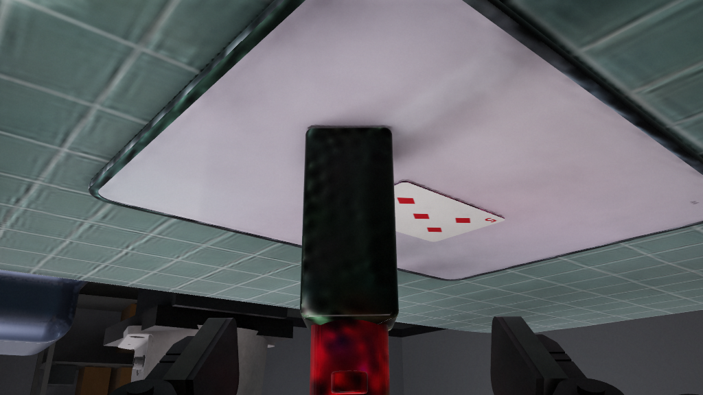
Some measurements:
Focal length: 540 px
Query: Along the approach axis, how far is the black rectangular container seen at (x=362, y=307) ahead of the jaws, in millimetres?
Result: 41 millimetres from the fingertips.
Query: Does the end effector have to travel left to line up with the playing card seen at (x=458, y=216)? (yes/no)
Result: no
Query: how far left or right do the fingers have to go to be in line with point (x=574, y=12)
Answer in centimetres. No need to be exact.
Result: Something like 6 centimetres to the right.
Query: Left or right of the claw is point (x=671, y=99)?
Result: Easy: right.
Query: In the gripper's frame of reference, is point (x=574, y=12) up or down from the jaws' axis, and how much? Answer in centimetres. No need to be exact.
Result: Move 9 centimetres up.
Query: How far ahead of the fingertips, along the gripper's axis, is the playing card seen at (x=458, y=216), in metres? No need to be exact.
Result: Close to 0.17 metres.
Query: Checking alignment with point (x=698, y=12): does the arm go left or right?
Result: Pretty sure it's right.
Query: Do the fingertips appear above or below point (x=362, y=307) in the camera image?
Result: The fingertips appear below point (x=362, y=307) in the camera image.
